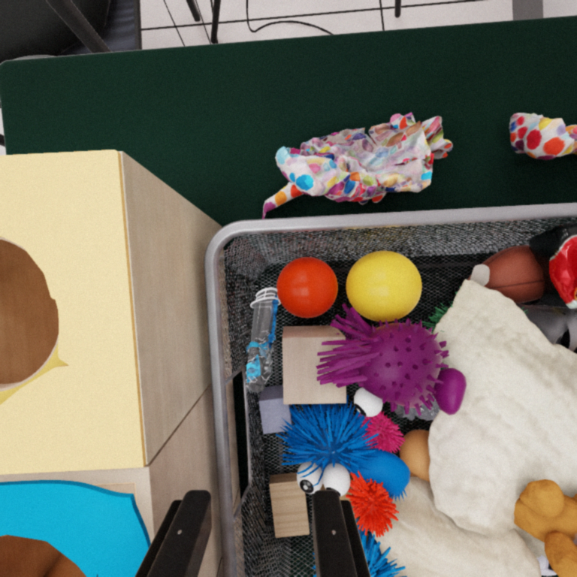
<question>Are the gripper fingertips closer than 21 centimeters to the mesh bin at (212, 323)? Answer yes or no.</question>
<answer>Yes</answer>
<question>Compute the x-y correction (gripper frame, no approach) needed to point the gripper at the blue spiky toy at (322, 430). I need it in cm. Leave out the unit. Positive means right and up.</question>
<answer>(3.7, -3.4)</answer>
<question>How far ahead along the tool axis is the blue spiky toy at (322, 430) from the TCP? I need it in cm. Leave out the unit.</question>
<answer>10.2</answer>
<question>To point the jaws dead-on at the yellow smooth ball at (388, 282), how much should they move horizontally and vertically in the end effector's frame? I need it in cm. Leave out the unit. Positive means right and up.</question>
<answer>(8.4, 8.3)</answer>
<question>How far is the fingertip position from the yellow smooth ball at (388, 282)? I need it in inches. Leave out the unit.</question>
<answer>6.0</answer>
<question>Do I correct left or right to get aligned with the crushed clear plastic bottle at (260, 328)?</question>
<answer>left</answer>
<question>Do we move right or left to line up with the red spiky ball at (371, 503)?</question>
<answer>right</answer>
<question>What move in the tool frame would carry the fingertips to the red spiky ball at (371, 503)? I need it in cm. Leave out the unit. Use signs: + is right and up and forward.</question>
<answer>(7.1, -7.9, 8.4)</answer>
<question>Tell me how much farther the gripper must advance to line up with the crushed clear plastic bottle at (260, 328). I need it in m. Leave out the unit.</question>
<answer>0.108</answer>
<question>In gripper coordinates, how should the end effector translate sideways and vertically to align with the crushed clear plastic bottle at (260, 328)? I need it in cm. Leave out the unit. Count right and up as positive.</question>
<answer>(-1.2, 4.6)</answer>
